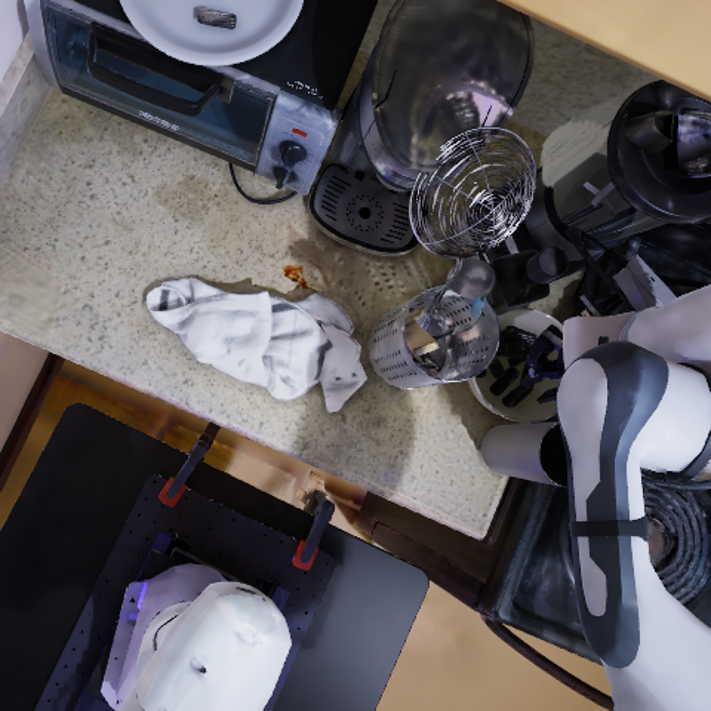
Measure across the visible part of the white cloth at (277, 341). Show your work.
Real span ≈ 29.6 cm
Edges: (151, 313), (359, 360)
Span in pixels = √((359 - 151)² + (360 - 313)²) = 213 px
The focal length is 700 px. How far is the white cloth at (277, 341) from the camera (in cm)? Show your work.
Distance from the camera = focal length · real span / span in pixels = 700 · 29.6 / 213 = 97.3 cm
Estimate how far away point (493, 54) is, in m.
0.721
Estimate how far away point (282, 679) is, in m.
1.003
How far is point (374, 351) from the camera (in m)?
0.975
